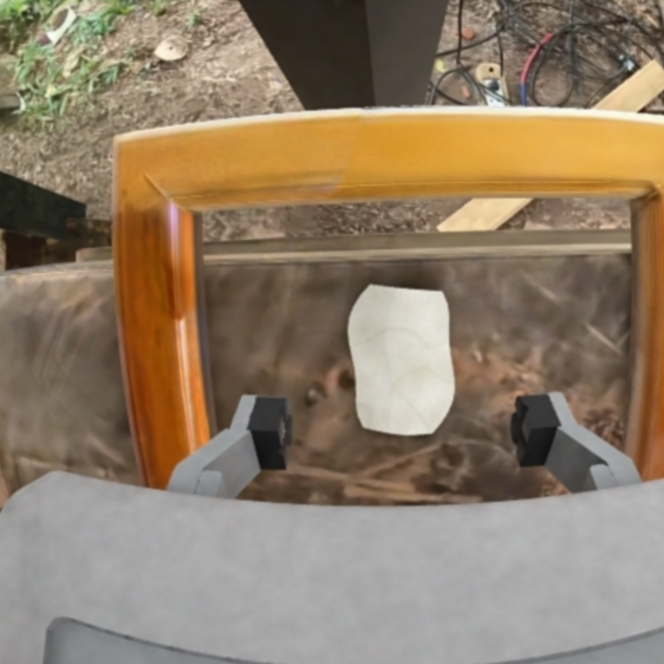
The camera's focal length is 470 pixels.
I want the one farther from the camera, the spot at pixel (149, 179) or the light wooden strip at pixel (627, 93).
the light wooden strip at pixel (627, 93)
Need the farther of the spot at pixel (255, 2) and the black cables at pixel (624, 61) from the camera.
the black cables at pixel (624, 61)
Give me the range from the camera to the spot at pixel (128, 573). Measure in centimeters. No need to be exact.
8 cm
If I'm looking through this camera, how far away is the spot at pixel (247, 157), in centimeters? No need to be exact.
20 cm
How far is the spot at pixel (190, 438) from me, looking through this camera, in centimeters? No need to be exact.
23 cm
